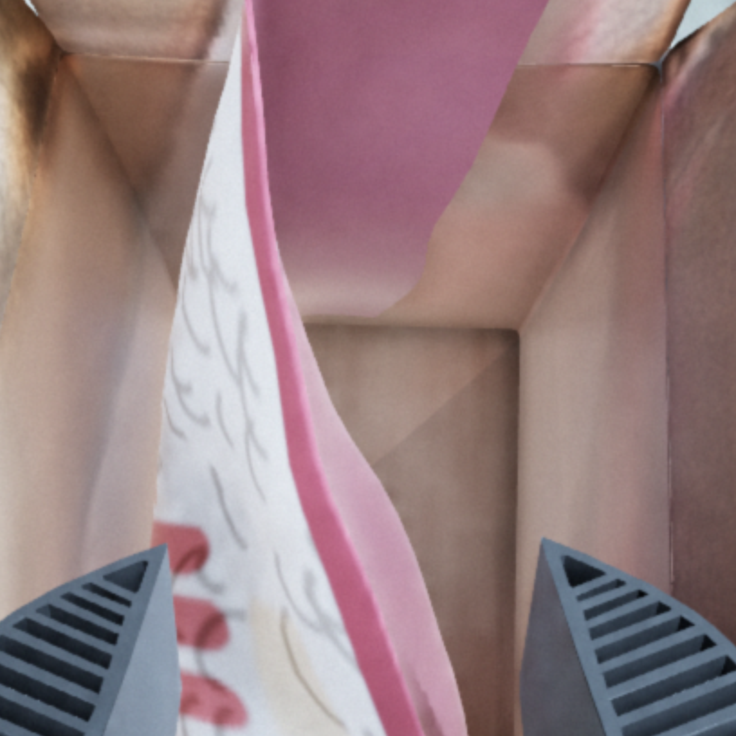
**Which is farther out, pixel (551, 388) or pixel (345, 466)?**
When pixel (551, 388) and pixel (345, 466) are compared by camera distance, the farther is pixel (551, 388).

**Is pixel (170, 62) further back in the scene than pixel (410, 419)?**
No.

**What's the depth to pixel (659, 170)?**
The distance between the camera and pixel (659, 170) comes out to 0.159 meters.

